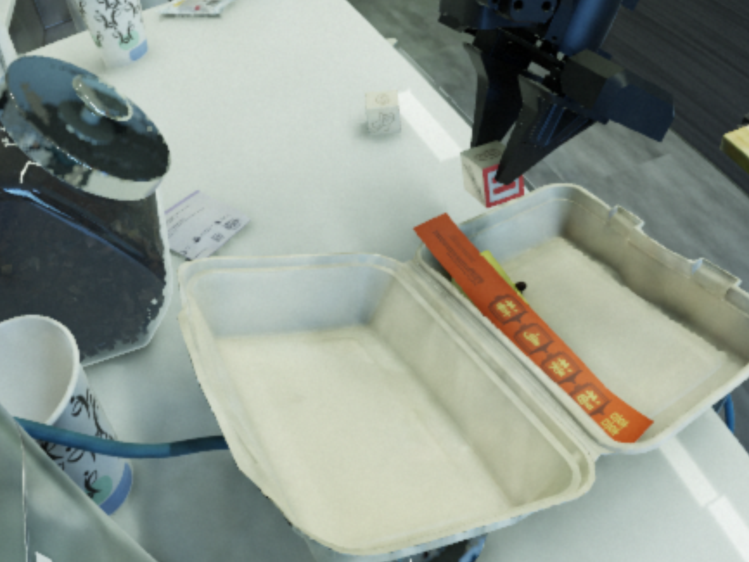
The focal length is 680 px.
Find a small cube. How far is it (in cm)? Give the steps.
Location: (474, 161)
Edge pixels: (481, 145), (500, 203)
Size in pixels = √((500 − 481)² + (203 − 145)²) = 61 px
Physical size ≈ 4.1 cm
Distance from the camera = focal length × physical size / size in pixels = 680 × 4.1 / 61 = 45.7 cm
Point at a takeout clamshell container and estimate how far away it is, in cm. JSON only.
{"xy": [301, 374], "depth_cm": 39.5}
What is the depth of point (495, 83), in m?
0.427
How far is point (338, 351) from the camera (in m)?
0.425
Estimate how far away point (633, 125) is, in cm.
33.6
